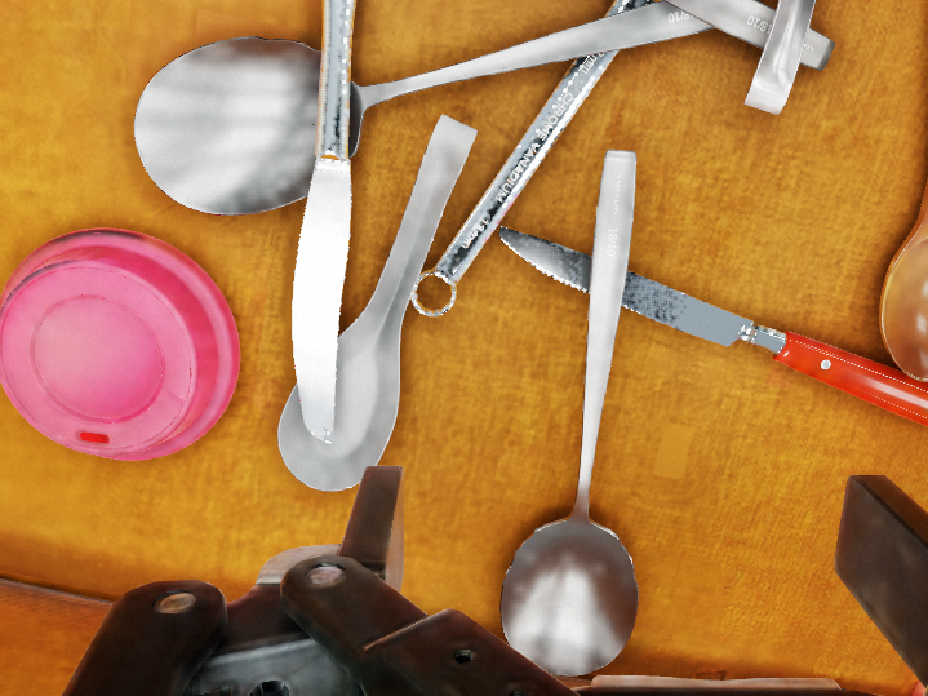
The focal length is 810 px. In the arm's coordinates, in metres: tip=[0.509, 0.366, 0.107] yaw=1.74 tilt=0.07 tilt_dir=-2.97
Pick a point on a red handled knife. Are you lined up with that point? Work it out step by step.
Red handled knife: pixel (642, 292)
Where the gripper would land: (544, 339)
Gap right in the picture ≈ 0.038 m
Gap up in the picture ≈ 0.021 m
Picture right, in the arm's axes = (cos(yaw), sin(yaw)) = (cos(1.74), sin(1.74)) = (-0.168, 0.986)
Picture up, in the arm's axes = (-sin(yaw), cos(yaw)) = (-0.986, -0.168)
Move = gap right × picture right + gap up × picture up = 0.038 × (-0.168, 0.986) + 0.021 × (-0.986, -0.168) = (-0.027, 0.034) m
Target = tip + move = (0.509, 0.366) + (-0.027, 0.034) = (0.482, 0.400) m
Distance to move = √((-0.027)² + 0.034²) = 0.043 m
Lined up (within 0.02 m)? 0.043 ≥ 0.02, so no
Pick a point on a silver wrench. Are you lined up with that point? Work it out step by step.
Silver wrench: pixel (479, 222)
Where the gripper would land: (544, 339)
Gap right in the picture ≈ -0.028 m
Gap up in the picture ≈ 0.047 m
Picture right, in the arm's axes = (cos(yaw), sin(yaw)) = (cos(1.74), sin(1.74)) = (-0.168, 0.986)
Picture up, in the arm's axes = (-sin(yaw), cos(yaw)) = (-0.986, -0.168)
Move = gap right × picture right + gap up × picture up = -0.028 × (-0.168, 0.986) + 0.047 × (-0.986, -0.168) = (-0.042, -0.036) m
Target = tip + move = (0.509, 0.366) + (-0.042, -0.036) = (0.467, 0.330) m
Distance to move = √((-0.042)² + (-0.036)²) = 0.055 m
Lined up (within 0.02 m)? 0.055 ≥ 0.02, so no
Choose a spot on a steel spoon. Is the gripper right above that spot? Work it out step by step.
Steel spoon: pixel (302, 456)
Where the gripper would land: (544, 339)
Gap right in the picture ≈ -0.101 m
Gap up in the picture ≈ -0.052 m
Picture right, in the arm's axes = (cos(yaw), sin(yaw)) = (cos(1.74), sin(1.74)) = (-0.168, 0.986)
Picture up, in the arm's axes = (-sin(yaw), cos(yaw)) = (-0.986, -0.168)
Move = gap right × picture right + gap up × picture up = -0.101 × (-0.168, 0.986) + (-0.052) × (-0.986, -0.168) = (0.068, -0.091) m
Target = tip + move = (0.509, 0.366) + (0.068, -0.091) = (0.577, 0.275) m
Distance to move = √(0.068² + (-0.091)²) = 0.114 m
Lined up (within 0.02 m)? 0.114 ≥ 0.02, so no
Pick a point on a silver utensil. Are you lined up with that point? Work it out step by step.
Silver utensil: pixel (587, 623)
Where the gripper would land: (544, 339)
Gap right in the picture ≈ 0.026 m
Gap up in the picture ≈ -0.134 m
Picture right, in the arm's axes = (cos(yaw), sin(yaw)) = (cos(1.74), sin(1.74)) = (-0.168, 0.986)
Picture up, in the arm's axes = (-sin(yaw), cos(yaw)) = (-0.986, -0.168)
Move = gap right × picture right + gap up × picture up = 0.026 × (-0.168, 0.986) + (-0.134) × (-0.986, -0.168) = (0.128, 0.048) m
Target = tip + move = (0.509, 0.366) + (0.128, 0.048) = (0.637, 0.414) m
Distance to move = √(0.128² + 0.048²) = 0.137 m
Lined up (within 0.02 m)? 0.137 ≥ 0.02, so no
